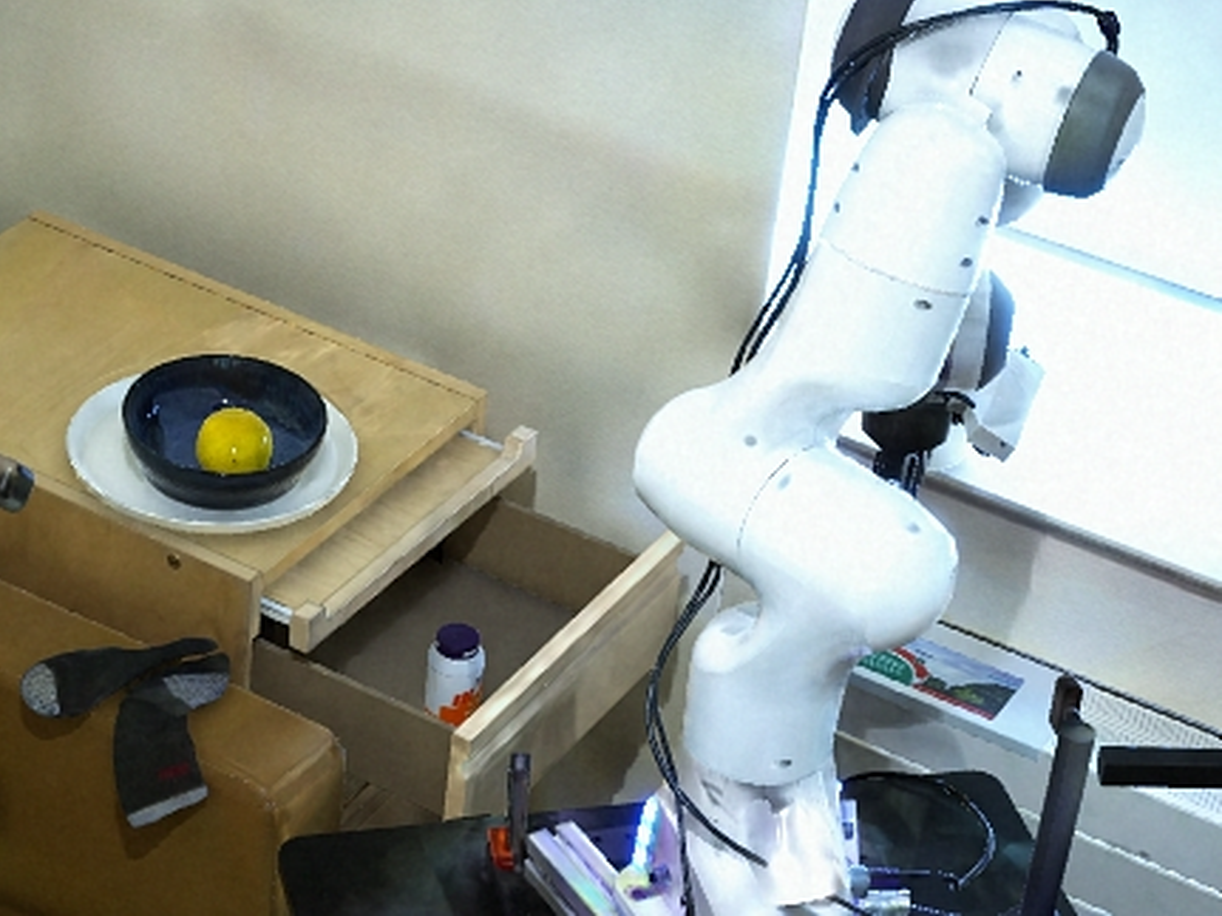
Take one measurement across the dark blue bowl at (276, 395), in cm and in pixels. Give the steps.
True size ≈ 17.9 cm
Edges: (125, 432), (325, 432)
Size in pixels = 325 - 125 = 200 px
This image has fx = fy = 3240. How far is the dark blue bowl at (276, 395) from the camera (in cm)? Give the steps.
Distance from the camera = focal length · true size / size in pixels = 3240 · 17.9 / 200 = 290.0 cm
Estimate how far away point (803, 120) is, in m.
2.938
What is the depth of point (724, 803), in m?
2.301
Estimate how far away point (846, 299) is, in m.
2.139
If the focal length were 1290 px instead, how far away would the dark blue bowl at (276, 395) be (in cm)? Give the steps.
Distance from the camera = focal length · true size / size in pixels = 1290 · 17.9 / 200 = 115.5 cm
